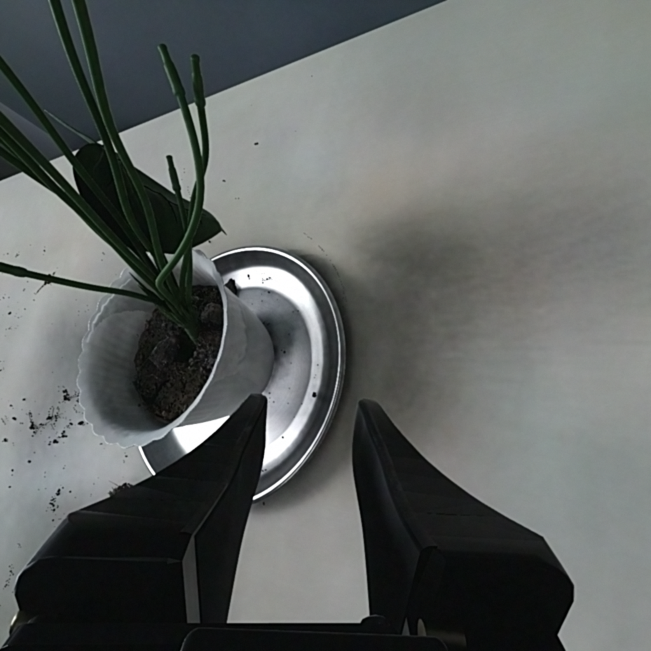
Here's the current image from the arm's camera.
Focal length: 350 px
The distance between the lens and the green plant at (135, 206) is 18.0 cm.
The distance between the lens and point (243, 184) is 34.8 cm.
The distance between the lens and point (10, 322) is 47.5 cm.
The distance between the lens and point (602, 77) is 22.5 cm.
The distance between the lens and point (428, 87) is 28.3 cm.
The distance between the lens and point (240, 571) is 23.7 cm.
